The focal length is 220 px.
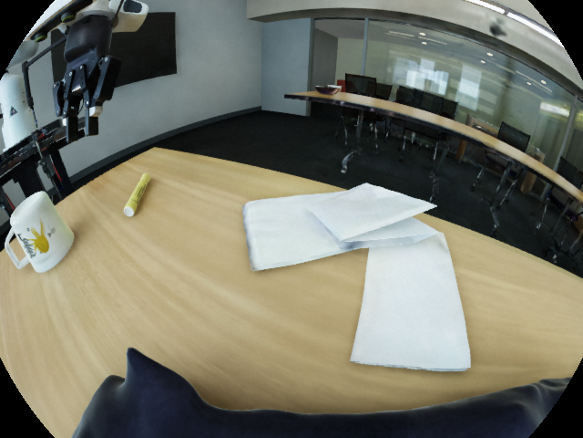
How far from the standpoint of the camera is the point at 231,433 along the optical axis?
6.1cm

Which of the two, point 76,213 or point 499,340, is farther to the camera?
point 76,213

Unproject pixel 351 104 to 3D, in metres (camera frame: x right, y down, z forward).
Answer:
(0.362, -0.694, 1.194)

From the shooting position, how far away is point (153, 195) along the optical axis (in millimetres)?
325

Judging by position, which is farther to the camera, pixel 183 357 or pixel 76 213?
pixel 76 213

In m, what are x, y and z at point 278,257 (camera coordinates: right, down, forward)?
(-0.013, 0.039, 0.223)

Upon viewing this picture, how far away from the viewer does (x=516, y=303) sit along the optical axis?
6.45 inches

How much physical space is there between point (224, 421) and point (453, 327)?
7.74 inches

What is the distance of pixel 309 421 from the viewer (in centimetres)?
8.2

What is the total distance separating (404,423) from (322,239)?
0.196 meters

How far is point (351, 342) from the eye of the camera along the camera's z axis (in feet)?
0.521

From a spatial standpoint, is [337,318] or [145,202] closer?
[337,318]

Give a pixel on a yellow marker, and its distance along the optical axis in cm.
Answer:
(133,205), 27.7 cm

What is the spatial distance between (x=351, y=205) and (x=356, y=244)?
52mm

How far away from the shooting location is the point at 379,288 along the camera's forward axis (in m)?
0.198

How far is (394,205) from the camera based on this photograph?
235 millimetres

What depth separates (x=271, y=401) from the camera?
0.392ft

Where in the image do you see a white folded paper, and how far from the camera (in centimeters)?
[411, 319], 16.6 centimeters

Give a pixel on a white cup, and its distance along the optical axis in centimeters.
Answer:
(40,237), 15.7 centimeters

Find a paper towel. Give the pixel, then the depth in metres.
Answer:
[358,219], 0.236 metres

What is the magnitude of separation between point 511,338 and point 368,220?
0.748ft
